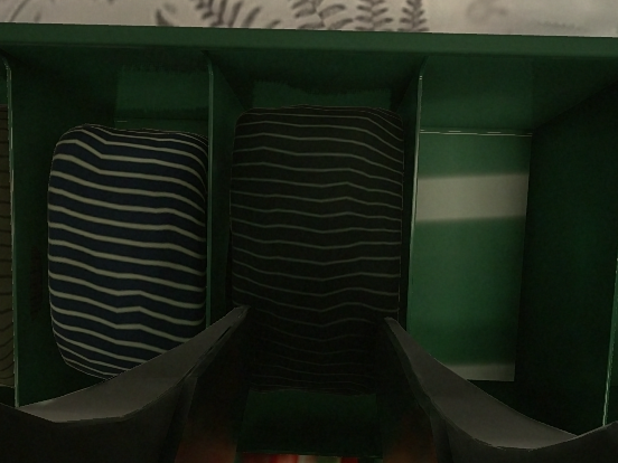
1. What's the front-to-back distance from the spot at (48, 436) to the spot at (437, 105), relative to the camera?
0.124 metres more distance.
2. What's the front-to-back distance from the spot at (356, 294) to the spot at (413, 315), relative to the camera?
0.066 metres more distance.
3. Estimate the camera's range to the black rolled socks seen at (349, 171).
Roughly 0.139 metres from the viewpoint.
